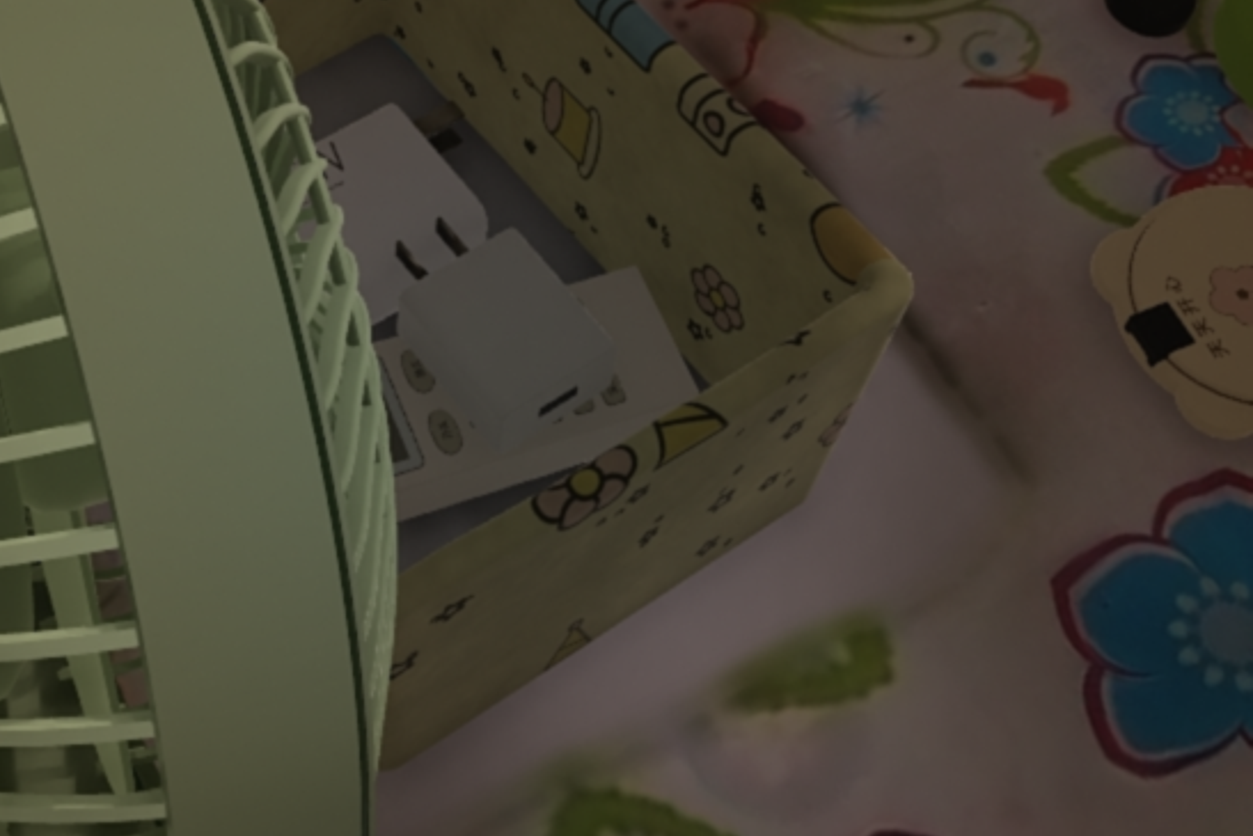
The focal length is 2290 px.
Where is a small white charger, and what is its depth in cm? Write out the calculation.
Location: (452, 319)
Edges: (430, 373), (553, 272)
Span in the image = √((553 − 430)² + (373 − 272)²) = 159 px
Real span ≈ 4.1 cm
Depth = focal length × real span ÷ span in the image = 2290 × 4.1 ÷ 159 = 59.1 cm
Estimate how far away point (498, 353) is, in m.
0.581
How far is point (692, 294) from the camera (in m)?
0.613
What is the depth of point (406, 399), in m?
0.599
